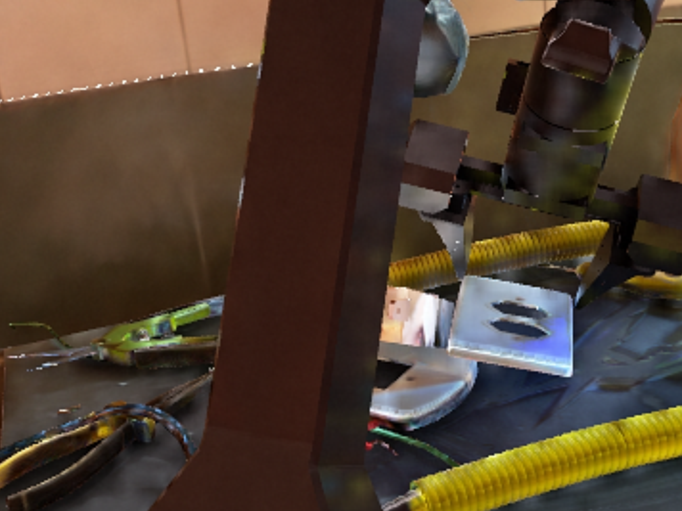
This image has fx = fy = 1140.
Between the yellow conduit seen at (x=612, y=446) and the green snips seen at (x=135, y=335), how far is it? Answer in a sentence.

distance from the green snips seen at (x=135, y=335) to the yellow conduit seen at (x=612, y=446) is roughly 34.6 cm

For this image, determine the depth of the yellow conduit seen at (x=612, y=446). Answer in a sentence.

Relative to the camera, the yellow conduit seen at (x=612, y=446) sits at a depth of 56.1 cm.

Depth reading at the spot at pixel (x=525, y=487)? Answer in a sentence.

The distance between the lens and the spot at pixel (x=525, y=487) is 54.8 cm.

Find the distance between the green snips seen at (x=135, y=335) and the camera. Answer in a sentence.

The image puts the green snips seen at (x=135, y=335) at a depth of 77.0 cm.

Compute the depth of the spot at pixel (x=560, y=79) in camera coordinates. Answer in a sentence.

Looking through the camera, the spot at pixel (x=560, y=79) is about 61.1 cm away.

What's the distance from my viewpoint to the spot at pixel (x=20, y=466)? Answer in a sentence.

Looking through the camera, the spot at pixel (x=20, y=466) is about 63.2 cm away.

Order the spot at pixel (x=677, y=205) and the spot at pixel (x=250, y=226) by distance to the camera: which is closest? Answer in a sentence.

Looking at the spot at pixel (x=677, y=205) and the spot at pixel (x=250, y=226), what sits nearer the lens is the spot at pixel (x=250, y=226).

